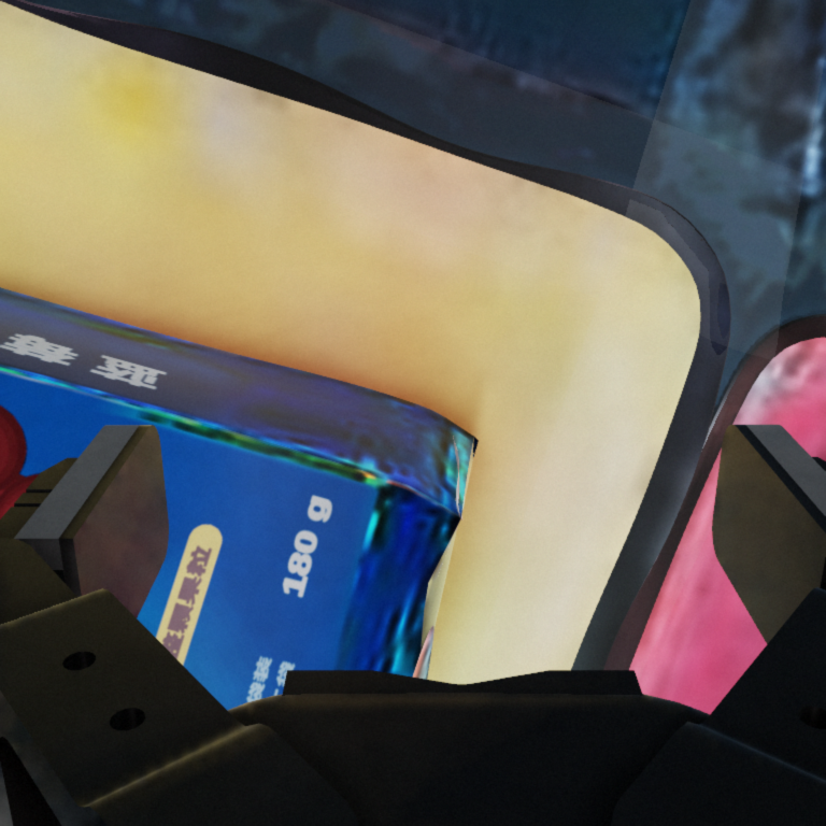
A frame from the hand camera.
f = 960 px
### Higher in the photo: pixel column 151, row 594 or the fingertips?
The fingertips are higher in the photo.

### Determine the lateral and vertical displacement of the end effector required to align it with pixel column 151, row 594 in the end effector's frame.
Move the gripper 7 cm left and 6 cm down.

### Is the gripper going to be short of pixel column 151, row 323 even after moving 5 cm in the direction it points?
yes

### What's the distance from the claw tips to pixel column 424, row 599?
Pixel column 424, row 599 is 10 cm away.

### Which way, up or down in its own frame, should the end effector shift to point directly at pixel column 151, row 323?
In the end effector's frame, pointing straight at pixel column 151, row 323 requires the gripper to move down.

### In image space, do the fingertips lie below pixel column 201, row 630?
No.

